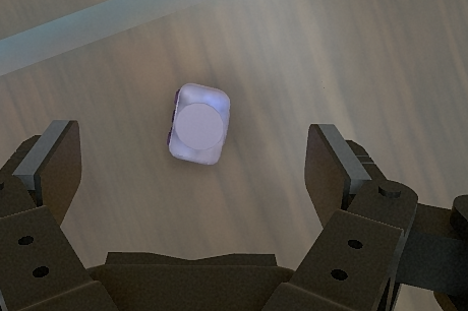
Operator: Left or right: where is the surface at (136, 141) relative to the jaws?
Robot: Left
Operator: What is the fingertip distance to the surface at (132, 18)?
Robot: 9.8 centimeters
